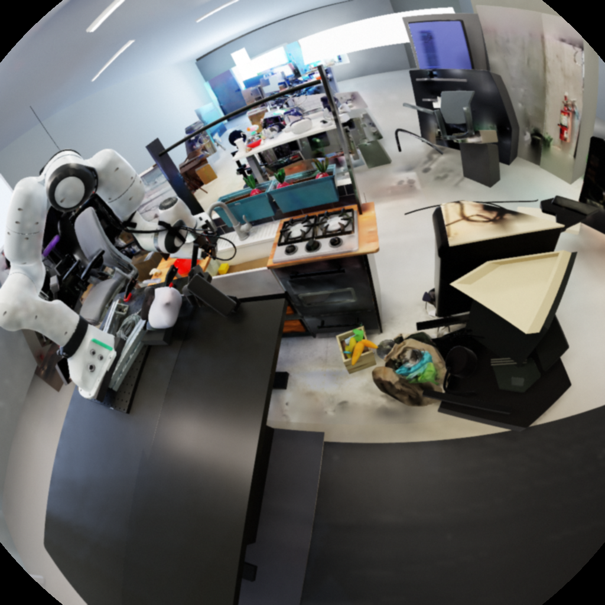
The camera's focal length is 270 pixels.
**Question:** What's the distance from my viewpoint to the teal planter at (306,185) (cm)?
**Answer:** 90.4

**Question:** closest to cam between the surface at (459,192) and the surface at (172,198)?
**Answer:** surface at (172,198)

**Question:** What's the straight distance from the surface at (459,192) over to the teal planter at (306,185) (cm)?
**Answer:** 144.7

